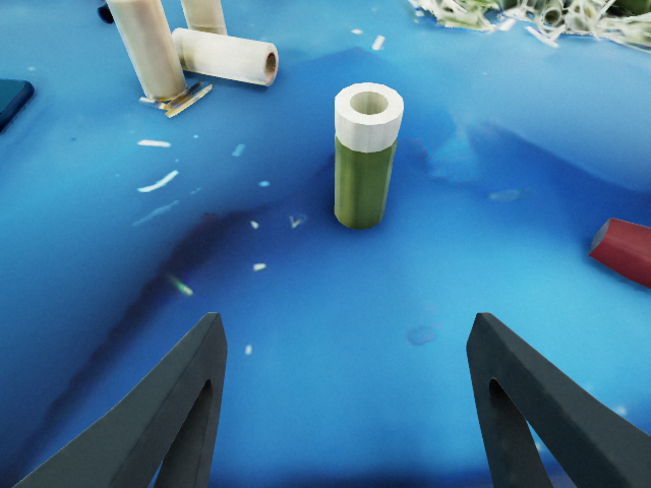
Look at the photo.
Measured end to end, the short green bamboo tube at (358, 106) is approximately 0.068 m.
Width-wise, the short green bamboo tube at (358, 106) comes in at 0.024 m.
